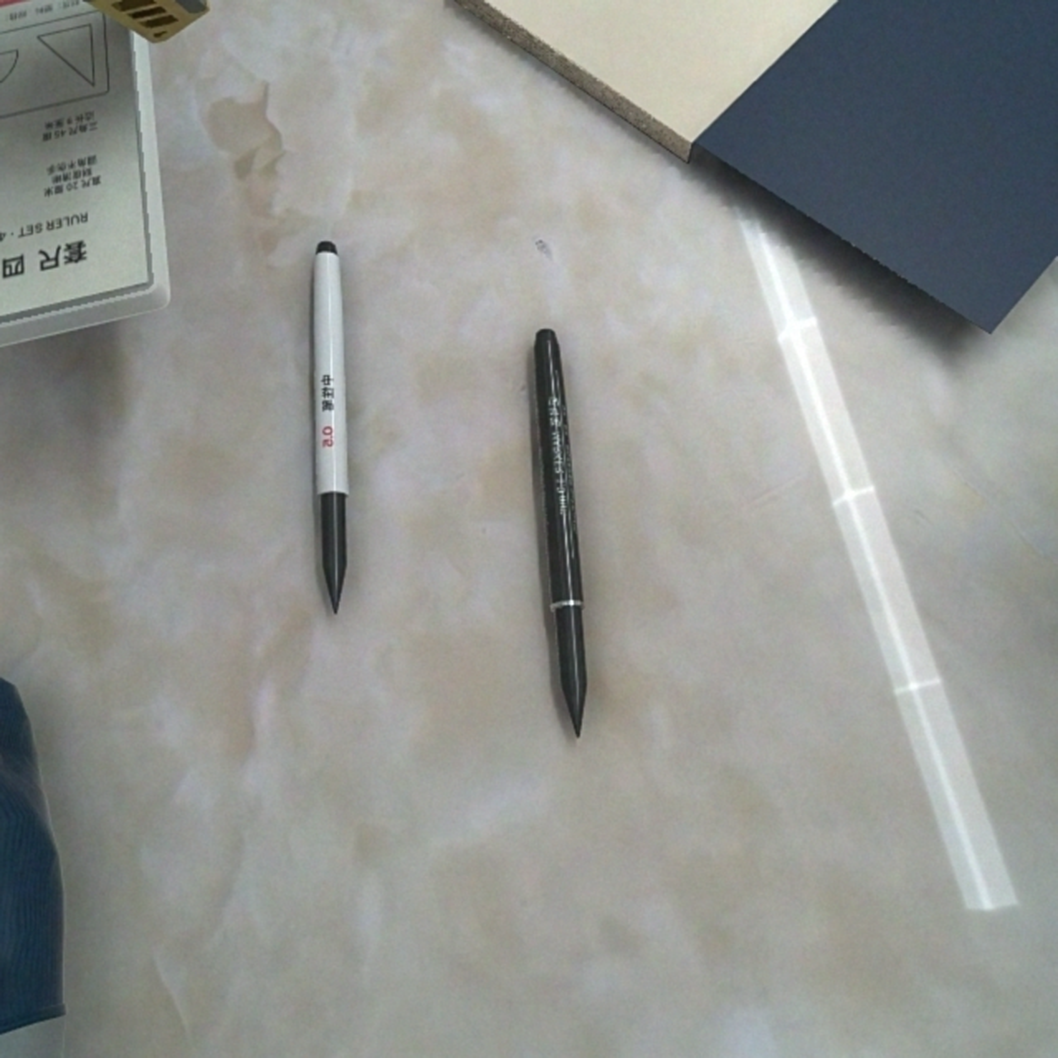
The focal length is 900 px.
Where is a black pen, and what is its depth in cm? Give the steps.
Position in the image: (566, 627)
Opposite edges: (546, 327), (577, 738)
Span in pixels = sqrt((577 - 546)**2 + (738 - 327)**2) = 412 px
Real span ~ 13.7 cm
Distance = focal length * real span / span in pixels = 900 * 13.7 / 412 = 29.9 cm
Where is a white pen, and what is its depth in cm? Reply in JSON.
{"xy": [326, 450], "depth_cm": 29.8}
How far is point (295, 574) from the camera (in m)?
0.295
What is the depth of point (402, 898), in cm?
26.4
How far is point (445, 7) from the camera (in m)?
0.368
